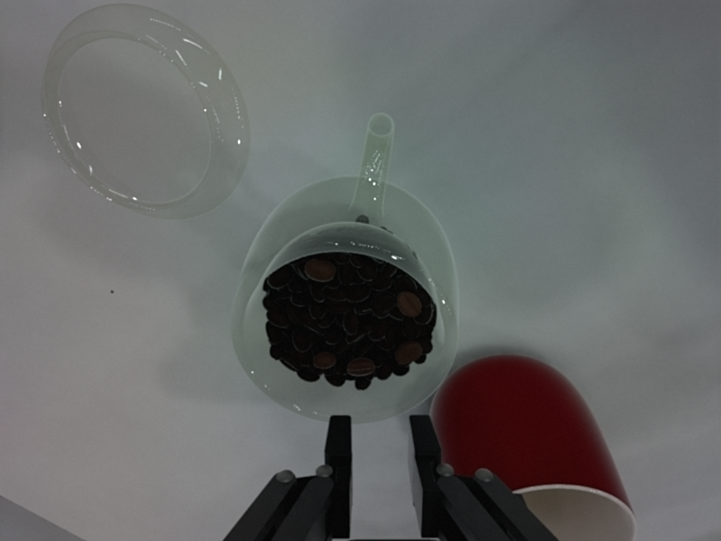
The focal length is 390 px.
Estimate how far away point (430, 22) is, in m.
0.162
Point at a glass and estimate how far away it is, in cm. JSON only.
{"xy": [386, 222], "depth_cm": 13.8}
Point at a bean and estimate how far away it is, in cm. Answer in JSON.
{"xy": [402, 354], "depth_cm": 15.8}
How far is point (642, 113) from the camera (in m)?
0.174
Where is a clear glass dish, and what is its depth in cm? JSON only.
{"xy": [108, 84], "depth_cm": 17.8}
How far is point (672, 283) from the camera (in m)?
0.211
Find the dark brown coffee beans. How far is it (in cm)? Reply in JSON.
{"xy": [346, 297], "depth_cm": 15.5}
